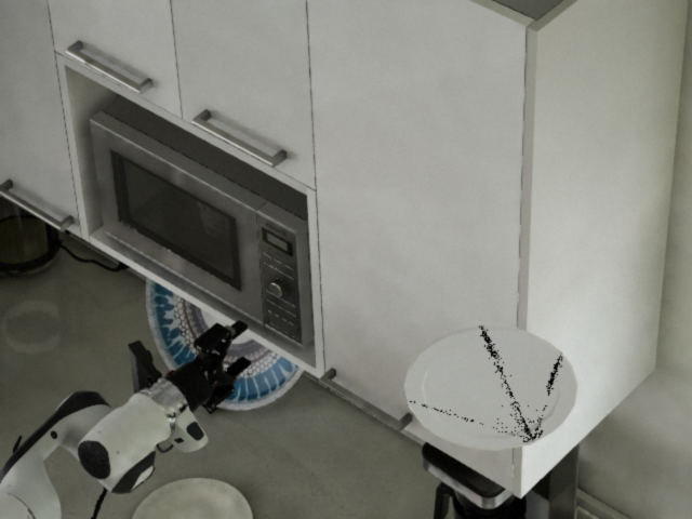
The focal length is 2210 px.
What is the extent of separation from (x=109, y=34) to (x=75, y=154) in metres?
0.344

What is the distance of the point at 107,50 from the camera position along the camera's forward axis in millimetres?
3620

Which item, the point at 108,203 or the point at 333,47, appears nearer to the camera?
the point at 333,47

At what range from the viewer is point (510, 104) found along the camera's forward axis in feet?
9.909

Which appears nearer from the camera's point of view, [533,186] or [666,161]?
[533,186]

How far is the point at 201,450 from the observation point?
14.090 feet

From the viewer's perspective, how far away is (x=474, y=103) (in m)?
3.071

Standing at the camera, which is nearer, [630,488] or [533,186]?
[533,186]

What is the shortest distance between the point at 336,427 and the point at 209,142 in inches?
37.19

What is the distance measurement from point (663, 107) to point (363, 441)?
4.036ft

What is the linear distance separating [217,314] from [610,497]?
795 mm

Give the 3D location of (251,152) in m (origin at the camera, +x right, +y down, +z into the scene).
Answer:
(-0.147, -0.166, 3.441)

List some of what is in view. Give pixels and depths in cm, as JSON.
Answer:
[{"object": "cabinet door", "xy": [270, 78], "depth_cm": 335.9}]

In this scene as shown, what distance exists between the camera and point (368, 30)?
10.306 feet

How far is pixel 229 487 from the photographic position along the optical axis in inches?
165.24

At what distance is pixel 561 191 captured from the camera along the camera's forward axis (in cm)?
316.4

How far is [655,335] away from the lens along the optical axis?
3664 millimetres

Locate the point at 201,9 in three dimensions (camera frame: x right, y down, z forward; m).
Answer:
(-0.221, -0.383, 3.383)
